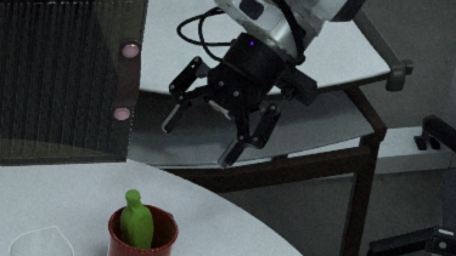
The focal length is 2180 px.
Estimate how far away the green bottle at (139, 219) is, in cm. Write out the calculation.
Actual size ≈ 4.0 cm
Edge pixels: (120, 219), (152, 219)
Apparent size = 152 - 120 = 32 px
Distance = focal length · actual size / apparent size = 2180 · 4.0 / 32 = 272.5 cm
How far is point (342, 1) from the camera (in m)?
2.702
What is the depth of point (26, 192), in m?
2.867
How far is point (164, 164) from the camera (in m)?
3.429
